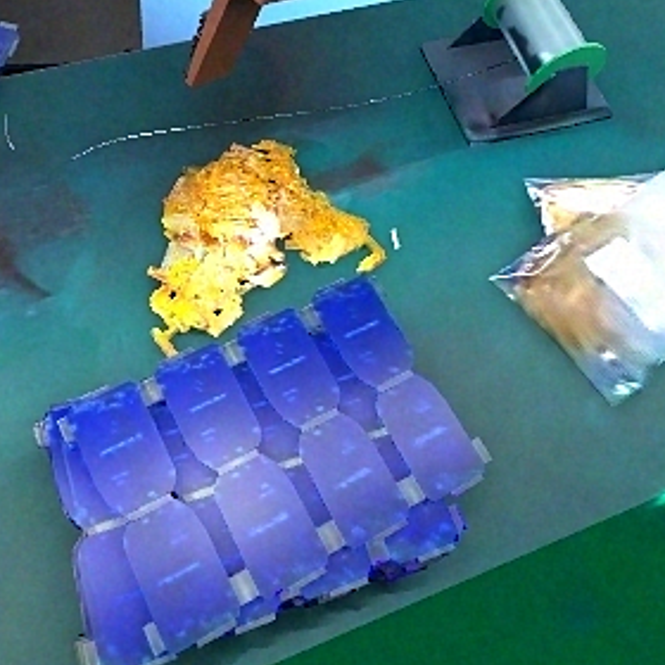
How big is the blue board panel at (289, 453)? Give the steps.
Actual size ≈ 15.4 cm
Edges: (126, 528), (434, 388)
Size in the image = sqrt((434 - 126)^2 + (528 - 388)^2) = 338 px
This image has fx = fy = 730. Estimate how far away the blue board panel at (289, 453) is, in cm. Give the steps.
Depth = focal length * actual size / size in the image = 730 * 15.4 / 338 = 33.3 cm
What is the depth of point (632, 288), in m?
0.442
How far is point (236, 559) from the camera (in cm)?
31.3
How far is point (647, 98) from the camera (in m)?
0.532
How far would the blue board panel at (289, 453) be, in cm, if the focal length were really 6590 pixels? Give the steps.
Depth = focal length * actual size / size in the image = 6590 * 15.4 / 338 = 300.3 cm
